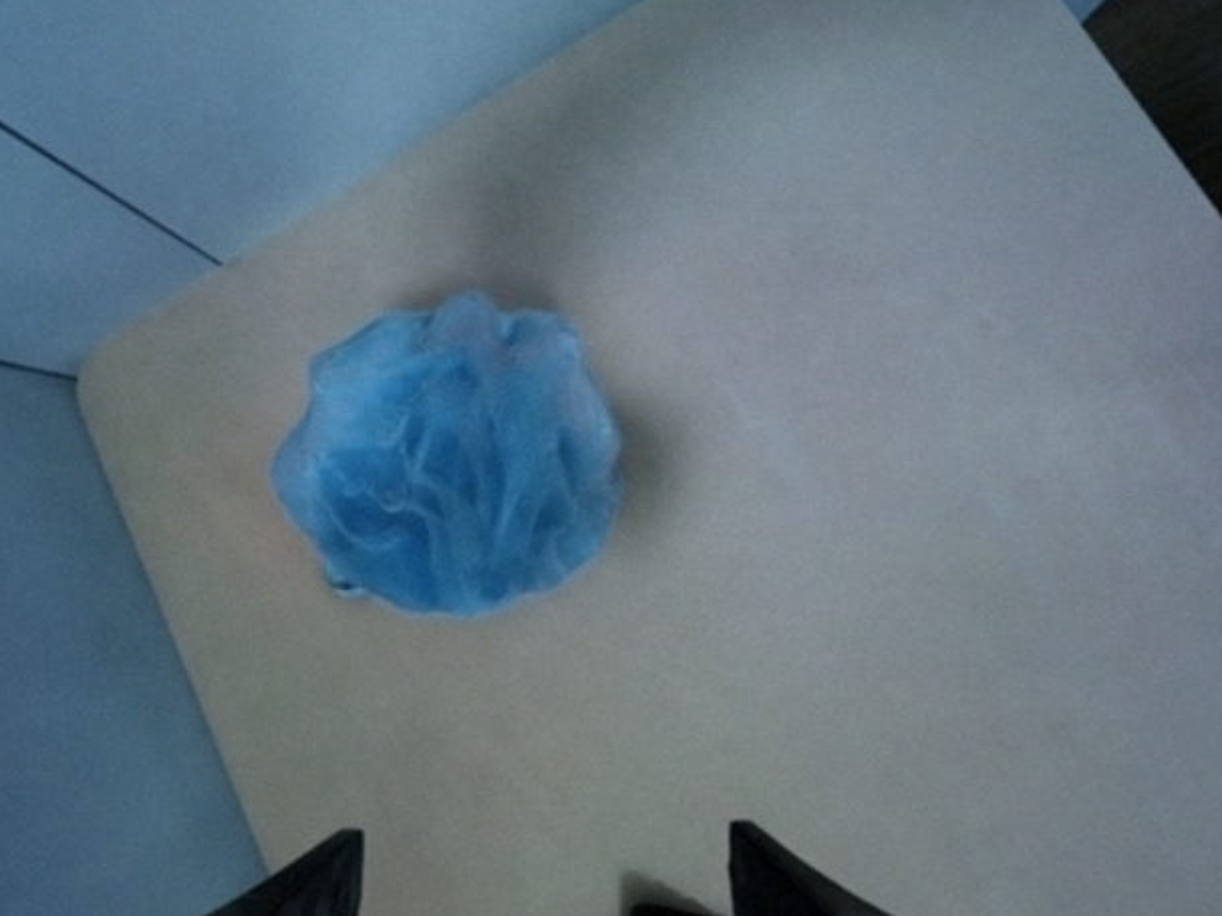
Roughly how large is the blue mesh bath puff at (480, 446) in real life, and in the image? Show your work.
Real span ≈ 13.3 cm
Edge pixels: (292, 524), (605, 396)
Span in pixels = √((605 - 292)² + (524 - 396)²) = 338 px
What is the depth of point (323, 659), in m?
0.265
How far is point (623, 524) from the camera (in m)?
0.247
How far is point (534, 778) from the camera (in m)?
0.246
